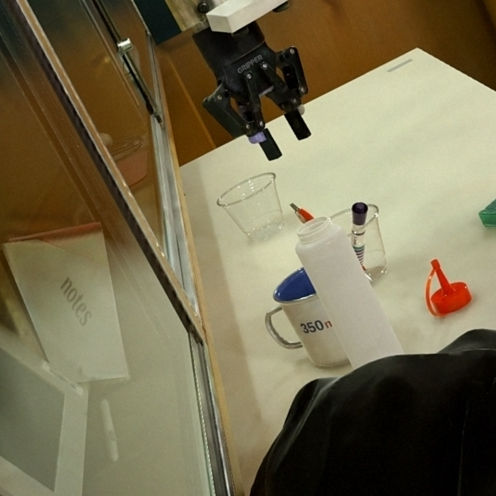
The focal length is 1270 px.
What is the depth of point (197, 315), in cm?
131.4
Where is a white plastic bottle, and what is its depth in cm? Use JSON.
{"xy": [333, 266], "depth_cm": 123.3}
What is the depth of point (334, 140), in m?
2.170
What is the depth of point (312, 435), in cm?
92.6
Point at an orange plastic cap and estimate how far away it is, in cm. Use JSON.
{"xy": [461, 293], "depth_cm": 132.9}
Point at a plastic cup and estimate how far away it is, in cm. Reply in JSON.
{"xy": [263, 203], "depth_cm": 182.7}
